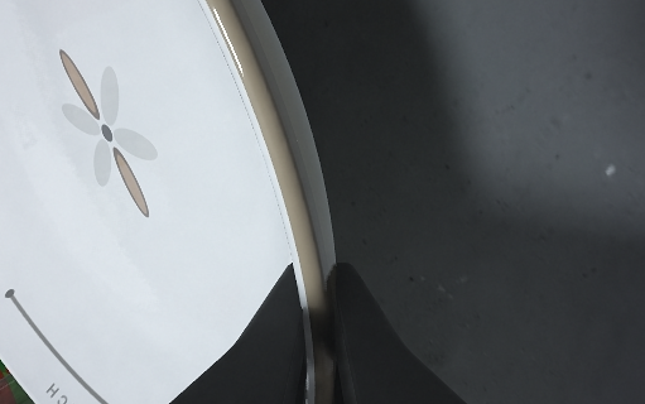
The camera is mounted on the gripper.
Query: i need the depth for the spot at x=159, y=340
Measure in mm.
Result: 198 millimetres
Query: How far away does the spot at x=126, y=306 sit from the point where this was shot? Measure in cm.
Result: 20.6 centimetres
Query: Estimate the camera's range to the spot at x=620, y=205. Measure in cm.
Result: 12.9 centimetres
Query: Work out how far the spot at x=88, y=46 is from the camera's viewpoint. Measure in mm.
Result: 160 millimetres
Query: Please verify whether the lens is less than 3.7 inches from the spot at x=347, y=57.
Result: no
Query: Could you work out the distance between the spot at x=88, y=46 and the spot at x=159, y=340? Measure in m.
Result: 0.087 metres
